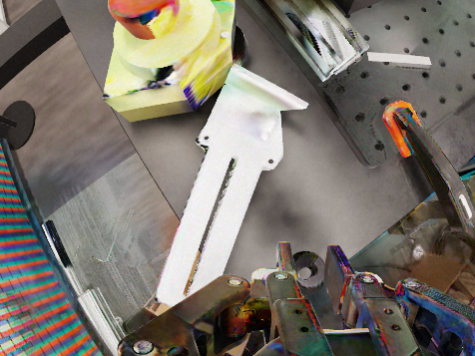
[INFO] forward reach from the jaw tips to the emergency stop button @ (182, 49): 2.9 cm.
[INFO] gripper approach offset of the white bracket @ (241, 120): 8.0 cm.
[INFO] EE vertical move in image to aim at the emergency stop button @ (182, 49): Up.
[INFO] TCP aim correction toward the white bracket: Left by 3.8 cm, up by 7.2 cm.
[INFO] required lateral move for the emergency stop button @ (182, 49): Left.
